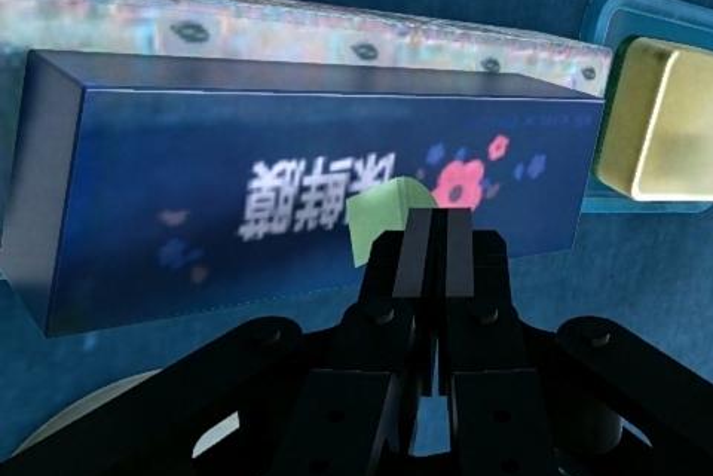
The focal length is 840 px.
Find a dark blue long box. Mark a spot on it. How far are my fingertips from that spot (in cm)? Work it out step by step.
Where the fingertips would meet: pixel (440, 261), depth ≈ 18.0 cm
Dark blue long box: pixel (225, 167), depth ≈ 19.0 cm
Forward = object depth − fingertip depth = 19.0 − 18.0 = 1.0 cm
Right of the fingertips ≈ -4.9 cm
Down from the fingertips ≈ -2.0 cm
Straight-line distance = √(forward² + right² + down²) = √(1.0² + (-4.9)² + (-2.0)²) = 5.4 cm
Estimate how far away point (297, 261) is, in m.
0.210
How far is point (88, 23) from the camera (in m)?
0.205
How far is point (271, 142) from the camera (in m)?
0.196
